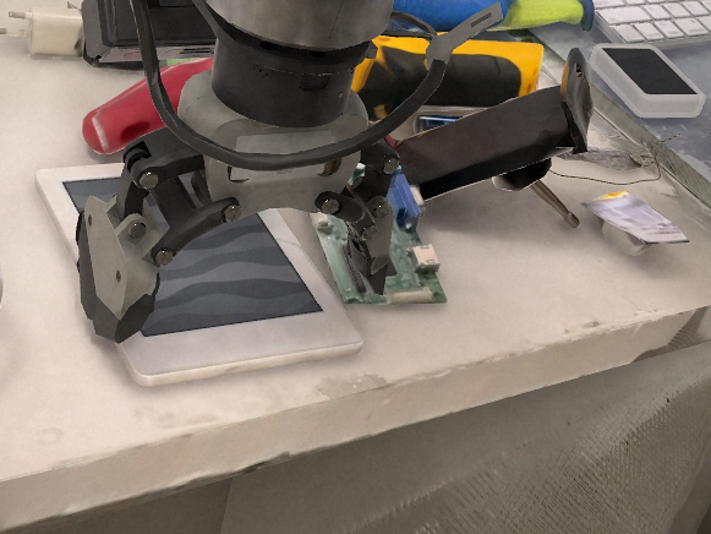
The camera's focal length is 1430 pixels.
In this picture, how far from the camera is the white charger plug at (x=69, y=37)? 821 millimeters.
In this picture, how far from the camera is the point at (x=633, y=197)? 791 millimeters.
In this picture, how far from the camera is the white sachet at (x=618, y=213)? 778 millimeters.
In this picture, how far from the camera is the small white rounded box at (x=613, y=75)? 908 millimeters.
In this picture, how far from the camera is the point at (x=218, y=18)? 557 millimeters.
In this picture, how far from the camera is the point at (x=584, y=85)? 750 millimeters.
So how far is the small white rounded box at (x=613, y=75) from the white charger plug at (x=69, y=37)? 340 millimeters.
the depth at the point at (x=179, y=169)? 574 millimeters.
